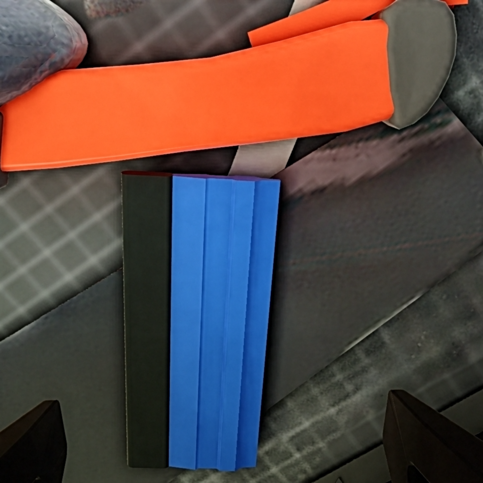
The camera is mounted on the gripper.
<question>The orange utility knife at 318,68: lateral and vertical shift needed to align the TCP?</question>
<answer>0.9 in to the right, 2.6 in up</answer>
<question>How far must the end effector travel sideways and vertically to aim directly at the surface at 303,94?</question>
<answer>0.8 in to the right, 2.3 in up</answer>
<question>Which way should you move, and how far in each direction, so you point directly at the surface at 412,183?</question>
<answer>2.1 in to the right, 1.3 in up</answer>
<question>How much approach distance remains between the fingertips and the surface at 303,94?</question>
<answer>approx. 1.6 in</answer>
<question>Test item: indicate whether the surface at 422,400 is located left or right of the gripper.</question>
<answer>right</answer>
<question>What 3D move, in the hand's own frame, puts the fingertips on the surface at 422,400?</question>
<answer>2.6 in to the right, 1.7 in down, 2.1 in forward</answer>
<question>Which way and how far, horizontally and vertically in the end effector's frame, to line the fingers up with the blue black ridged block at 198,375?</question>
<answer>0.3 in to the left, 1.0 in down</answer>
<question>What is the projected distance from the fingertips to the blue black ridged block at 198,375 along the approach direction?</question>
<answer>approx. 1.8 in</answer>
